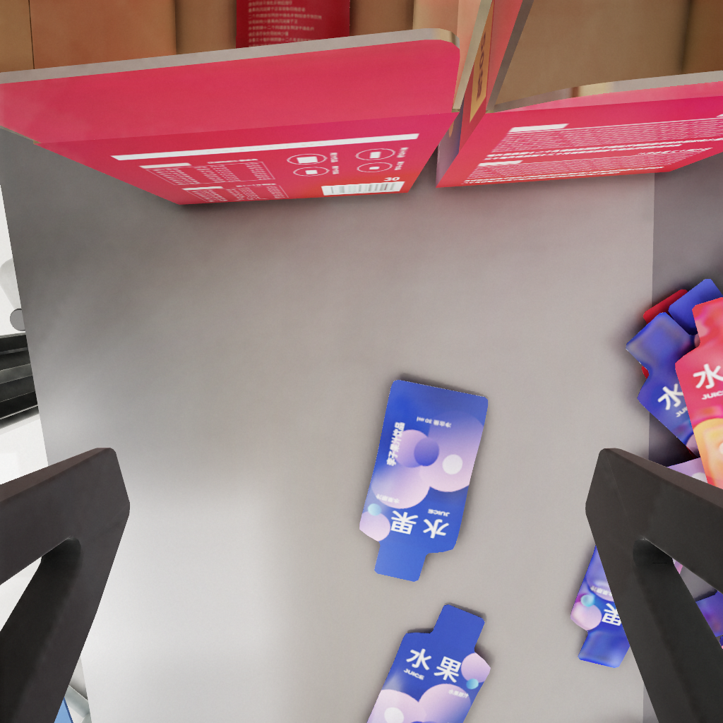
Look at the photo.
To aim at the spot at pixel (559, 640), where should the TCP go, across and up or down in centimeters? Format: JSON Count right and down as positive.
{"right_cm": 14.3, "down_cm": 28.0}
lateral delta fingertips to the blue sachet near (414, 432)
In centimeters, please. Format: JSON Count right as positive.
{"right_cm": 3.5}
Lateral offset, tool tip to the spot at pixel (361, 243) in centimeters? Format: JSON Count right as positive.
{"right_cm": 0.1}
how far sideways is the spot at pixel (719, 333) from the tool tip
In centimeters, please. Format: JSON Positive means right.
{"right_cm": 21.5}
